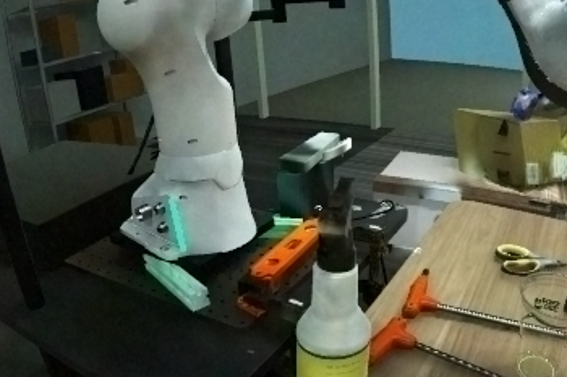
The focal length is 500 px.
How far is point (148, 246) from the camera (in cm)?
72.0
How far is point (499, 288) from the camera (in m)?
0.671
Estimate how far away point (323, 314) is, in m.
0.417
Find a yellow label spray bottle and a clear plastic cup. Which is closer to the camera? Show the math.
Yellow label spray bottle: pixel (331, 321), depth ≈ 41.5 cm
Clear plastic cup: pixel (548, 306), depth ≈ 50.9 cm
Comparison: 41.5 < 50.9
Closer to the camera: yellow label spray bottle
